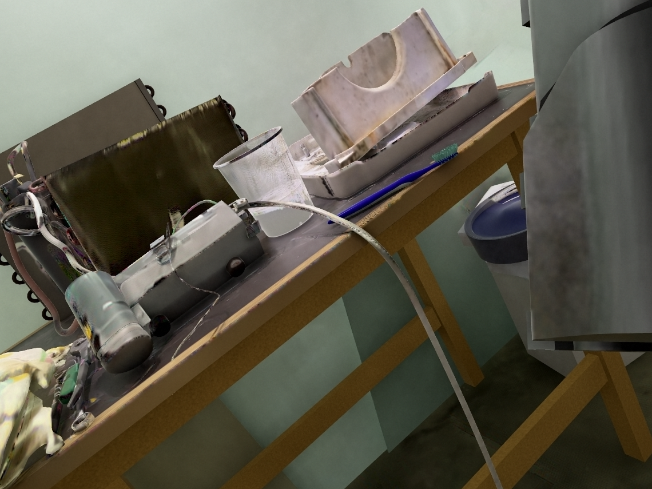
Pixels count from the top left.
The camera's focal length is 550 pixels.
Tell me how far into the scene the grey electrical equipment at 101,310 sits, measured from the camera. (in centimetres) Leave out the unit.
60.3

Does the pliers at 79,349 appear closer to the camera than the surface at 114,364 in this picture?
no

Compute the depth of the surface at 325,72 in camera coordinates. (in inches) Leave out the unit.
38.0

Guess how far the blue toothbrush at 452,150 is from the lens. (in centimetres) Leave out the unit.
69.1

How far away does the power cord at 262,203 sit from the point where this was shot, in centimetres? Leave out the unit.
74.2

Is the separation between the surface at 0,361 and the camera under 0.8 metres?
yes

